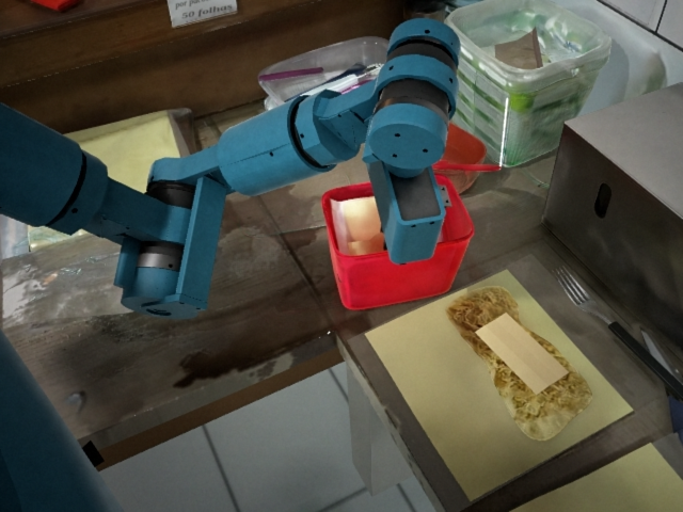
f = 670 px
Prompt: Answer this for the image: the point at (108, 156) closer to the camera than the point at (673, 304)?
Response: no

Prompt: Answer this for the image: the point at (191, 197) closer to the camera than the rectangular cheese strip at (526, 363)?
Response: yes

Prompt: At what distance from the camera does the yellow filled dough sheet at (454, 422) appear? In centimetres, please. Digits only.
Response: 73

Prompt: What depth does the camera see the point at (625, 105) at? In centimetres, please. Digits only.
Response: 83

